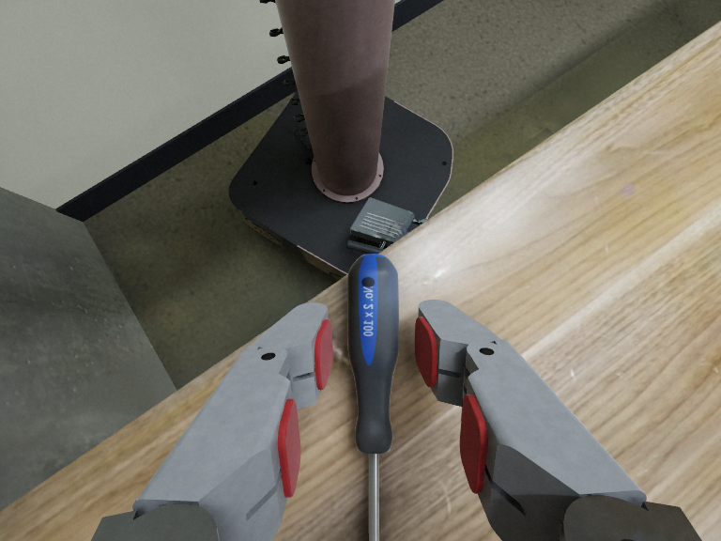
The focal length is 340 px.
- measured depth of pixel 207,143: 119 centimetres
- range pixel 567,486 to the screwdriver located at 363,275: 13 centimetres
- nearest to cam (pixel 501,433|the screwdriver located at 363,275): pixel 501,433
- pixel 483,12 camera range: 131 centimetres
